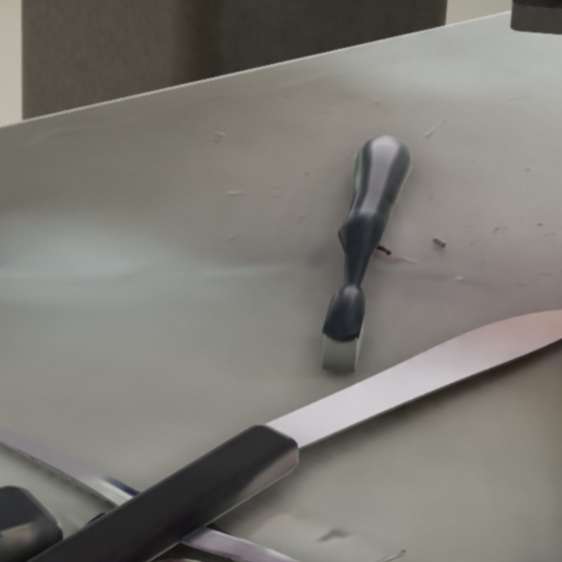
Give me the range from the camera to point (301, 4). (in m) Just the number. 1.10
Find the distance between point (299, 303) and the camera. (in m) Just the number. 0.71
Please tell me the depth of the dark slender utensil at (375, 182) as seen from the camera. (in m) Just the number. 0.74
is point (522, 422) more distant from the lens than point (145, 1) No.
Tell me which of point (405, 114) and point (135, 7) is more distant from the lens. point (135, 7)
Tell me the distance between the camera and point (308, 531). (in m) Just the number. 0.61
